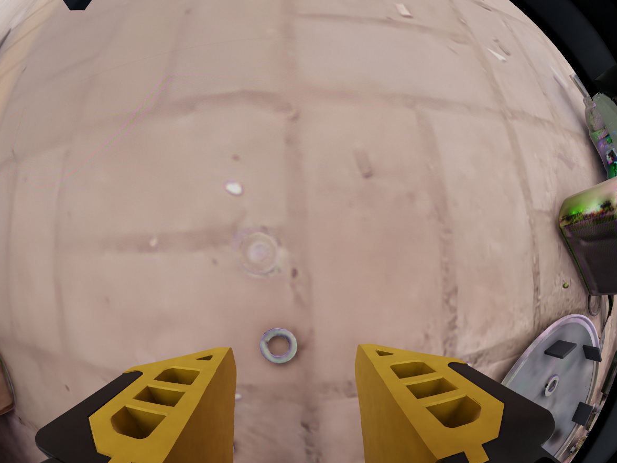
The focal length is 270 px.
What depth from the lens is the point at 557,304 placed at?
0.538ft

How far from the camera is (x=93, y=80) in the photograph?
172mm

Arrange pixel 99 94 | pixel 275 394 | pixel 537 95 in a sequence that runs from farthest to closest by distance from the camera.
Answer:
pixel 537 95
pixel 99 94
pixel 275 394

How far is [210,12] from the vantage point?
0.186 m

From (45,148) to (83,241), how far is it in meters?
0.125

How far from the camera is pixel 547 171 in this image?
0.181 m

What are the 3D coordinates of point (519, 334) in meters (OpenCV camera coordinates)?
(0.174, 0.084, 0.159)

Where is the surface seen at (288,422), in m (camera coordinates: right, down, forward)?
(-0.013, 0.126, 0.144)

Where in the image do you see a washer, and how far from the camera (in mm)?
(292, 350), 147 mm

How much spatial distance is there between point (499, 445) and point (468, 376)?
0.027m

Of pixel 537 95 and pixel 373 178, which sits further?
pixel 537 95

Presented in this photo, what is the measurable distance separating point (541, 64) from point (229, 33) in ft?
1.268

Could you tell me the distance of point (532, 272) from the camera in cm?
16.6

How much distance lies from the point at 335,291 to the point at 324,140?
98mm

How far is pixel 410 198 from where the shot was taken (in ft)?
0.551

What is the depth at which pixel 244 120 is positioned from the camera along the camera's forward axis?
0.170 meters

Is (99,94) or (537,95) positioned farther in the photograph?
(537,95)

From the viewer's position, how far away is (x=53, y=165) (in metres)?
0.158
